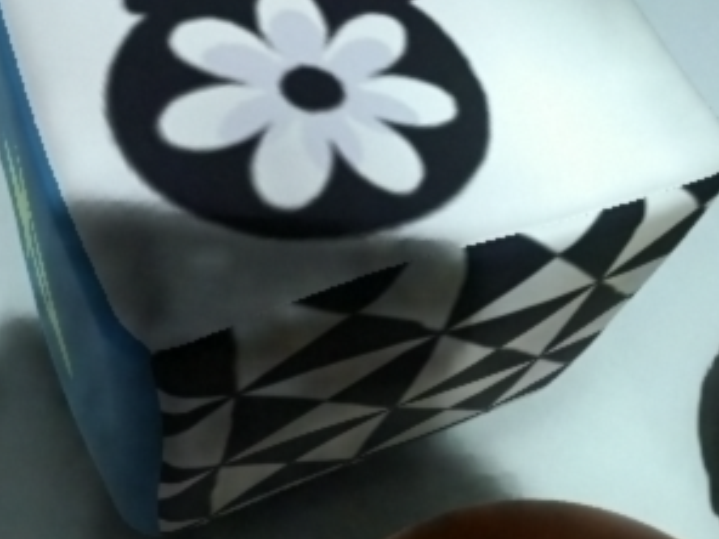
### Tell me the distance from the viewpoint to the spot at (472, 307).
The depth is 12.6 cm.

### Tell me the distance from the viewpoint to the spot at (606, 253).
The depth is 13.0 cm.

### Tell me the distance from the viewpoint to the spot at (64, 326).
The depth is 13.8 cm.

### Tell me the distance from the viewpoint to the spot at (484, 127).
The depth is 12.1 cm.

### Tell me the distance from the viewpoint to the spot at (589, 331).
The depth is 16.2 cm.

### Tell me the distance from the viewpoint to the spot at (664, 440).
The depth is 19.7 cm.

